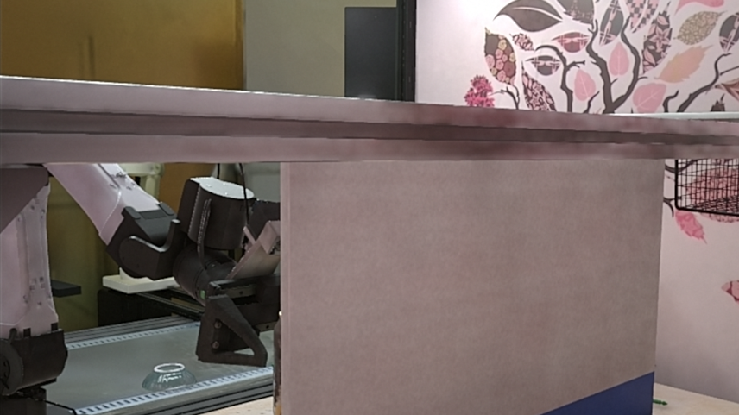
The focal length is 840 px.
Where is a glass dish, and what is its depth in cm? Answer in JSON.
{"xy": [167, 379], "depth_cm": 130.8}
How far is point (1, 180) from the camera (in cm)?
29.1
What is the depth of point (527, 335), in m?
0.917
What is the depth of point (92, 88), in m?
0.308
